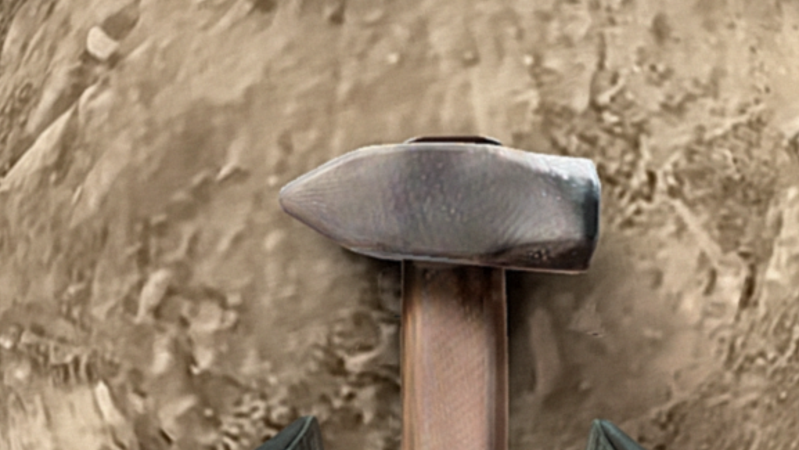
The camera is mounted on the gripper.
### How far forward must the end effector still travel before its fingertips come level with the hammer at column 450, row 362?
approximately 25 mm

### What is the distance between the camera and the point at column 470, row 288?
approximately 116 mm

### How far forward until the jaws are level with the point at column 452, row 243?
approximately 31 mm

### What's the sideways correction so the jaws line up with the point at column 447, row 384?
1 mm to the left

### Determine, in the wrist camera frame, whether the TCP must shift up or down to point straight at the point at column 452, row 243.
up

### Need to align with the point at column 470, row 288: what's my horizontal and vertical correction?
4 mm to the right; 20 mm up

